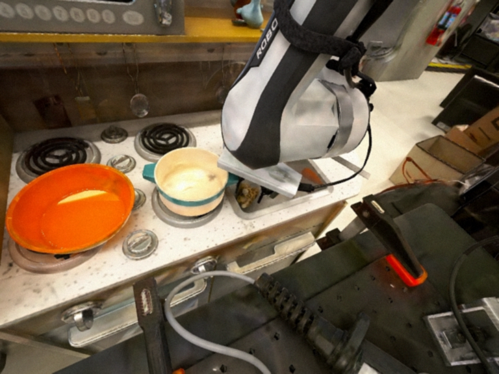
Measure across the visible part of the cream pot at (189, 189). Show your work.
Real size ≈ 13.0 cm
Opposite edges: (166, 153), (216, 206)
Size in the image = sqrt((216 - 166)^2 + (206 - 153)^2) = 73 px
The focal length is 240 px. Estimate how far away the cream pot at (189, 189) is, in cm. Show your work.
Distance = focal length * real size / size in the image = 240 * 13.0 / 73 = 42.7 cm
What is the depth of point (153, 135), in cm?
53.1
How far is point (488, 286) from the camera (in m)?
0.29
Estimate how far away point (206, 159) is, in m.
0.46
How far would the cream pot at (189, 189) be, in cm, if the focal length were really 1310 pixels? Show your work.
Distance = focal length * real size / size in the image = 1310 * 13.0 / 73 = 233.3 cm
